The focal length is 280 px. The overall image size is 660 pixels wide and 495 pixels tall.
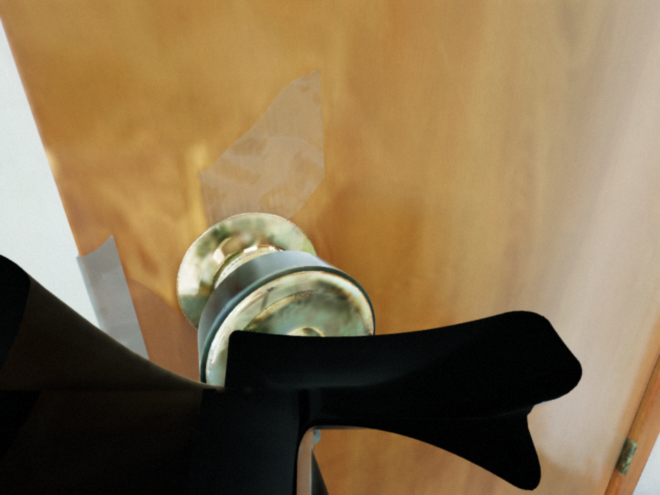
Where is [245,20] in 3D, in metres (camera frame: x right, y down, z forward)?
(-0.033, -0.088, 0.108)

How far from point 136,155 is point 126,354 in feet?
0.36

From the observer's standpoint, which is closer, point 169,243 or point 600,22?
point 169,243

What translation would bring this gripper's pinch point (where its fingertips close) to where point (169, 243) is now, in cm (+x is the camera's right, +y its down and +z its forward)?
(-5.7, -4.9, 3.1)

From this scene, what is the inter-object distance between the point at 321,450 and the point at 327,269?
0.17 meters

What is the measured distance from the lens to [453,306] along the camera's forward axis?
217 mm

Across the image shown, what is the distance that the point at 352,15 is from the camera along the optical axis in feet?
0.41

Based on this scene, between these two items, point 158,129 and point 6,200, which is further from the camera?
point 6,200

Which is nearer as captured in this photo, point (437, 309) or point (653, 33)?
point (437, 309)

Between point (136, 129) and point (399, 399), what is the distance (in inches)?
4.77

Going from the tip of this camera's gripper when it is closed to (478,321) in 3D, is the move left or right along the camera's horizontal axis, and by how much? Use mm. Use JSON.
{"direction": "right", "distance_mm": 18}

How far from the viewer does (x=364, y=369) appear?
0.90 inches

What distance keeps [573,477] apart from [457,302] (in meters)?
0.65

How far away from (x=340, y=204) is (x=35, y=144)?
0.61m

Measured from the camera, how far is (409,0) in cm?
13.6

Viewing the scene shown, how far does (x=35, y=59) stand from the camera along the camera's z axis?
8.6 cm

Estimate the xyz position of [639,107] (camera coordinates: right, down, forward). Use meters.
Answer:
(0.302, -0.137, 0.273)

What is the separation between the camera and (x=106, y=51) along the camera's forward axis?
0.09 metres

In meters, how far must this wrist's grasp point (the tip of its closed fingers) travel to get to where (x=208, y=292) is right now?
0.06

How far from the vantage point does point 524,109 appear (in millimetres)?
196

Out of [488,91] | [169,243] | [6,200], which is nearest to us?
[169,243]

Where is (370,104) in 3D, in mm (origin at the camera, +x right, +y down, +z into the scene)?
(21, -72, 141)

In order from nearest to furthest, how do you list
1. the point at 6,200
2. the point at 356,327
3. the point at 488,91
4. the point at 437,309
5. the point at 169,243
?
the point at 356,327
the point at 169,243
the point at 488,91
the point at 437,309
the point at 6,200

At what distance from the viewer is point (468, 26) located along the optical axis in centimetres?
15.6

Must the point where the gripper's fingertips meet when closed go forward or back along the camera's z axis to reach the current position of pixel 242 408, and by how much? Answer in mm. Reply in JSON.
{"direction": "back", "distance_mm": 62}

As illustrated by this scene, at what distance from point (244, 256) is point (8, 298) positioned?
10.6 cm

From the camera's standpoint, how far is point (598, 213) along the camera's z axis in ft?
0.96
